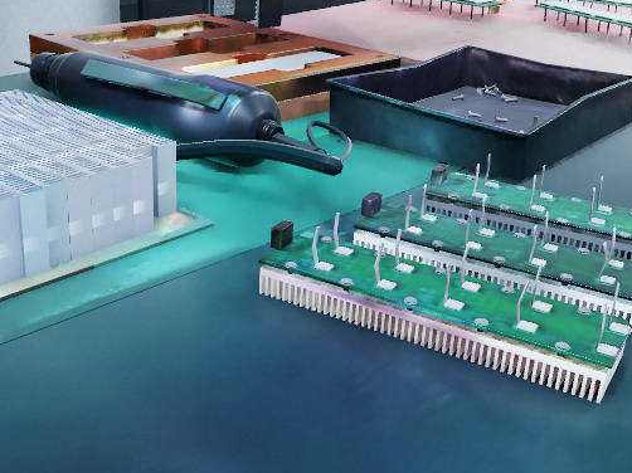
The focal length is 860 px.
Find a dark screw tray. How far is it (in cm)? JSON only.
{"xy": [426, 118], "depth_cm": 62.5}
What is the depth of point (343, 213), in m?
0.53
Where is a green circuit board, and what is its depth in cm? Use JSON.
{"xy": [526, 330], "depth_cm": 36.4}
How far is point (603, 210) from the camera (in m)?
0.49
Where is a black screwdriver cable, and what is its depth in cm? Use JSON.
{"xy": [288, 152], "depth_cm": 50.0}
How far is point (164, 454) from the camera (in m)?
0.31
